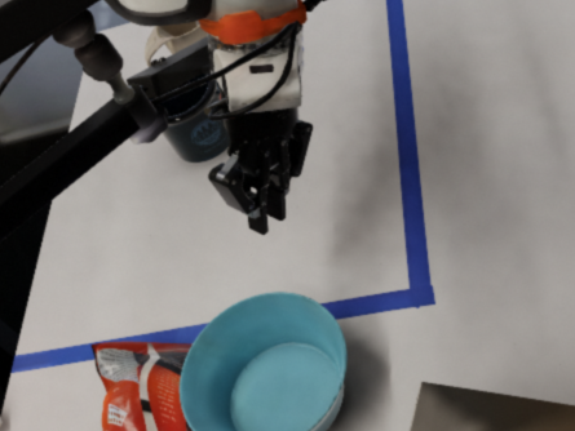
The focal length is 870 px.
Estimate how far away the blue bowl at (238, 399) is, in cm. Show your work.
Real size ≈ 17.0 cm
Opposite edges: (180, 373), (345, 373)
Size in the image = 345 - 180 = 165 px
Distance = focal length × real size / size in the image = 870 × 17.0 / 165 = 89.6 cm
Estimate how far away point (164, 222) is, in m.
1.129
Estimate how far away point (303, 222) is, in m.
1.051
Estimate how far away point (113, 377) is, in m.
0.920
